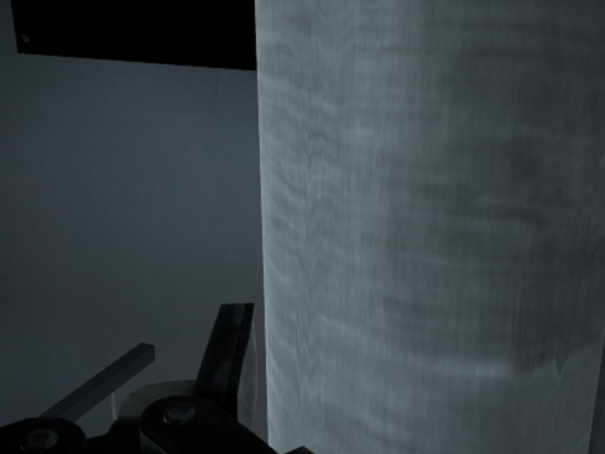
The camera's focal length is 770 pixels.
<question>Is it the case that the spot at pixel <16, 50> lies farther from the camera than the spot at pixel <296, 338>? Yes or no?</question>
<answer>yes</answer>
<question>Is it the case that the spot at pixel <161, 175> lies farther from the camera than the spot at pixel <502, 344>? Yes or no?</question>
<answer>yes</answer>
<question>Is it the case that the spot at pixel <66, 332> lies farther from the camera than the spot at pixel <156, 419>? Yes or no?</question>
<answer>yes</answer>
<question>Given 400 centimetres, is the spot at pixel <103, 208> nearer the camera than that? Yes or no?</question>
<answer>yes</answer>
